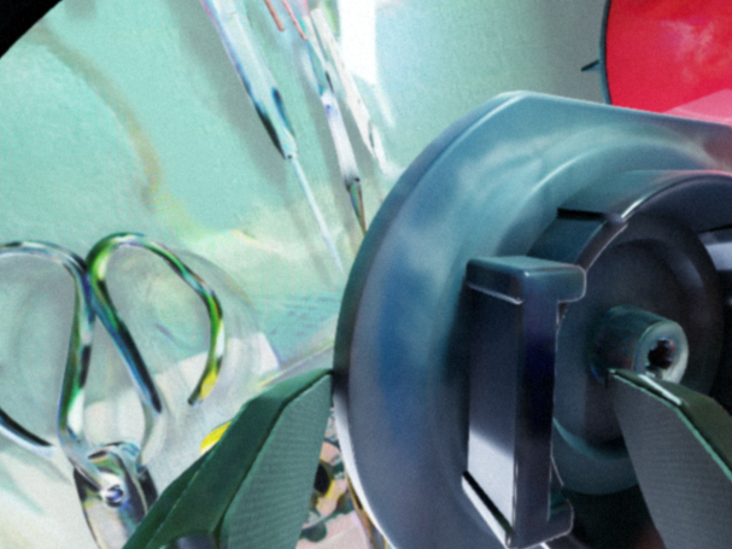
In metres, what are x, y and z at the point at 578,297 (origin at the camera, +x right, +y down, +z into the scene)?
(0.047, 0.005, 0.081)

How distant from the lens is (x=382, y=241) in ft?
0.318

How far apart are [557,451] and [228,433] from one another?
0.092m

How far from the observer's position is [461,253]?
10.0cm

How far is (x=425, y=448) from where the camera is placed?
0.106 meters

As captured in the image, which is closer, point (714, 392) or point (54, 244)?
point (714, 392)

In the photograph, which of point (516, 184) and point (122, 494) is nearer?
point (516, 184)

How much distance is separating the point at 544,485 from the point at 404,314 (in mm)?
49

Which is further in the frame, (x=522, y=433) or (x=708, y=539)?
(x=522, y=433)

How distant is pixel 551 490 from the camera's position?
9.4 cm

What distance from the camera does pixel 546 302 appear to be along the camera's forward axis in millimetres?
79

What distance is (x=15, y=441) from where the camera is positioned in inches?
8.59

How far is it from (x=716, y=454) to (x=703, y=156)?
0.346 ft

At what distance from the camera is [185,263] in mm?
224

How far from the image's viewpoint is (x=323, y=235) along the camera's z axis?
23.3 cm

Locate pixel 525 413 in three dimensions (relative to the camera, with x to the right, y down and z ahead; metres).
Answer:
(0.035, 0.029, 0.082)

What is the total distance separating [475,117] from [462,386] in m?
0.068
